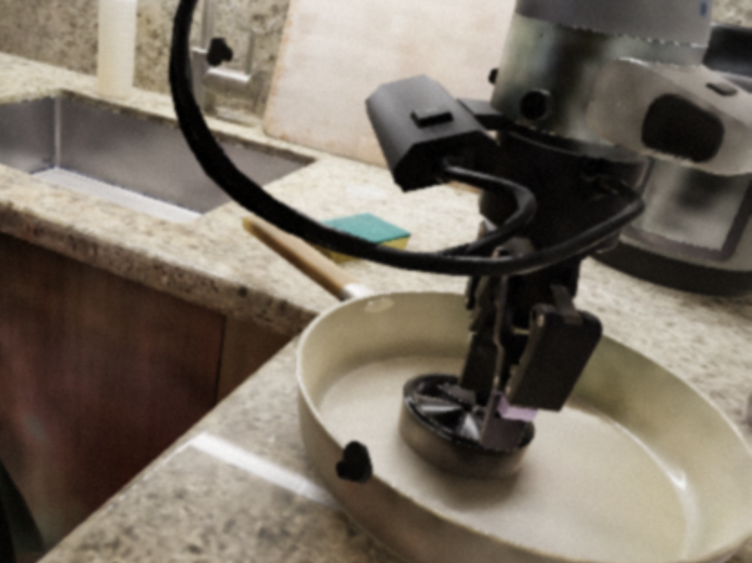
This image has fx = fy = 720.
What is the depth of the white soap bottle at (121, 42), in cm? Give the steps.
Actual size ≈ 5.9 cm
Edge pixels: (98, 41), (134, 43)
Size in the image = √((134 - 98)² + (43 - 41)²) = 36 px
Depth = focal length × actual size / size in the image = 720 × 5.9 / 36 = 118.0 cm
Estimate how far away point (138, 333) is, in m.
0.789
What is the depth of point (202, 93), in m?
1.232
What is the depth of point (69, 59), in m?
1.413
